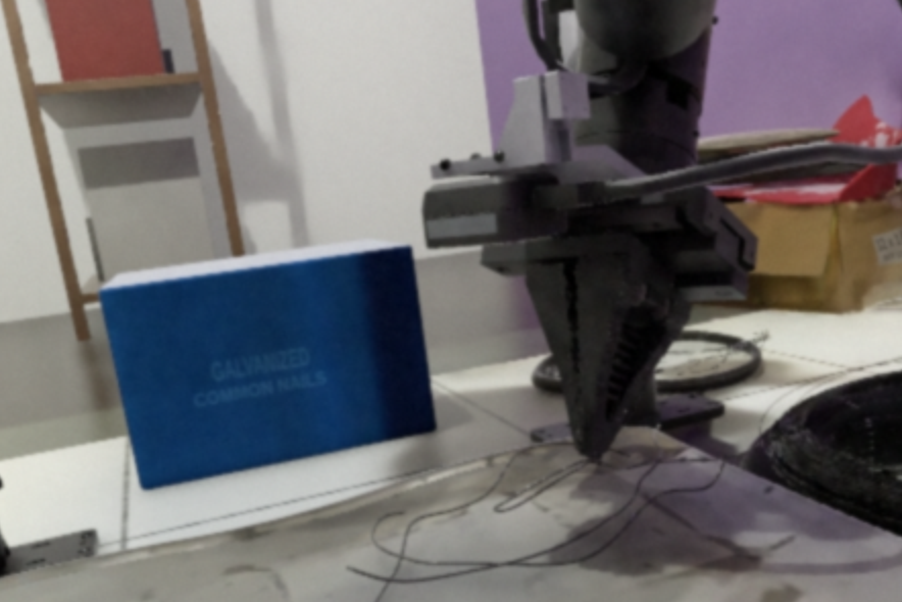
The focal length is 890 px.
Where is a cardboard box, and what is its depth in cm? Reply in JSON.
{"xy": [843, 274], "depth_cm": 134.9}
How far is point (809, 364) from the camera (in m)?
1.100
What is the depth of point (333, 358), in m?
0.949
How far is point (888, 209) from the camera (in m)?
1.392
